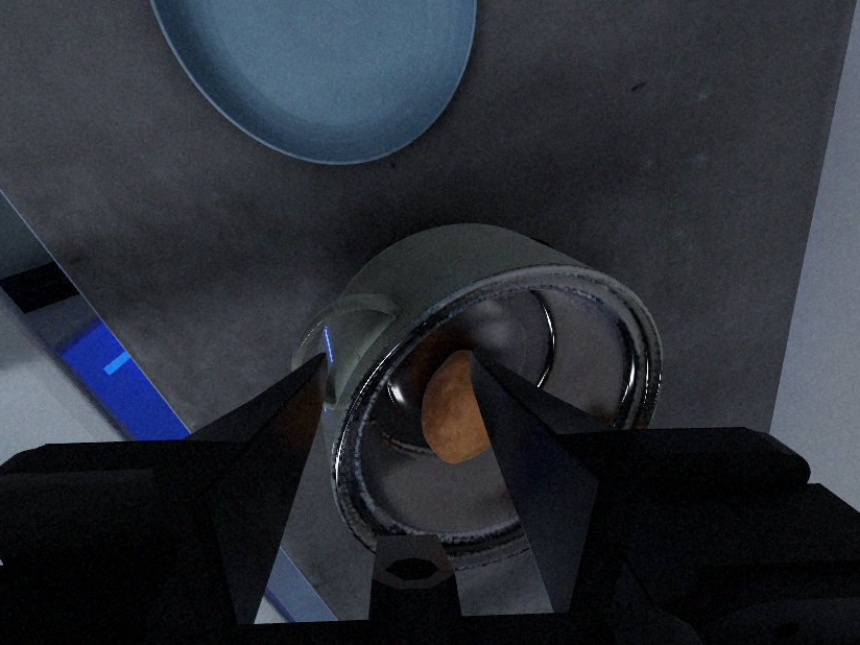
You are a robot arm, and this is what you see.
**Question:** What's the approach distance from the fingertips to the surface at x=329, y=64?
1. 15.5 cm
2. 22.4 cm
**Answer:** 1.

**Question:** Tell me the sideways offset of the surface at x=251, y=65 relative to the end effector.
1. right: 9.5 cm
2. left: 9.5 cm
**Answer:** 2.

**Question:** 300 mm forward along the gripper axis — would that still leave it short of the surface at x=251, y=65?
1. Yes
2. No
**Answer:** 2.

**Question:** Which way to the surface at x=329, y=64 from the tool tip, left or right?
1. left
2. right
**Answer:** 1.

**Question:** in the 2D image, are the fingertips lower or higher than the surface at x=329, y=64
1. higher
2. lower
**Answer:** 2.

